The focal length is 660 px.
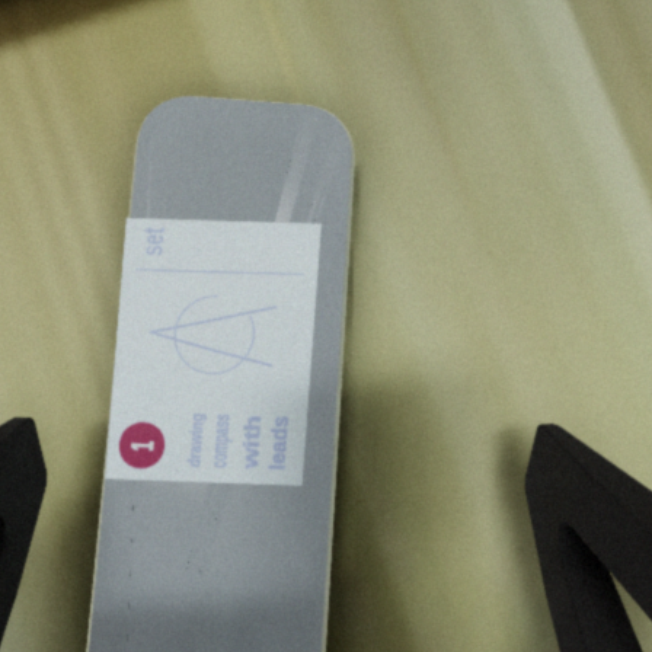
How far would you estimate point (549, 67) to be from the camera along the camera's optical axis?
147 millimetres

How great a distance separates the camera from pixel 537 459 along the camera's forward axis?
0.108 metres

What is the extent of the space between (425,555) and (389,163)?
0.084 metres

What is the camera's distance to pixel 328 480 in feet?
0.415

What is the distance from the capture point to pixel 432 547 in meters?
0.144

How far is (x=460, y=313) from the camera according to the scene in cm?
14.5

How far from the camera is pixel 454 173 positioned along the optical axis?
0.476 ft

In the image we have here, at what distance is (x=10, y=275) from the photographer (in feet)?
0.459

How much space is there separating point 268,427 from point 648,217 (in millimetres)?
96

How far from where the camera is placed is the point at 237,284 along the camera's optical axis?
0.410 feet

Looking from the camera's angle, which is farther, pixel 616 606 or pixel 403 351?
pixel 403 351

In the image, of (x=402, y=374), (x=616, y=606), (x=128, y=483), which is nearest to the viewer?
(x=616, y=606)

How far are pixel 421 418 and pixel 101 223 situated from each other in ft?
0.263

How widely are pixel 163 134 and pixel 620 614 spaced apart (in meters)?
0.109

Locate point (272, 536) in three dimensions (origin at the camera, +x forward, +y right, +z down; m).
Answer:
(0.125, -0.010, 0.038)

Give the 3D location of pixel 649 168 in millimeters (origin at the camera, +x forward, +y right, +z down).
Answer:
(148, 73, -36)

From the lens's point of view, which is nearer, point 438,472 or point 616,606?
point 616,606
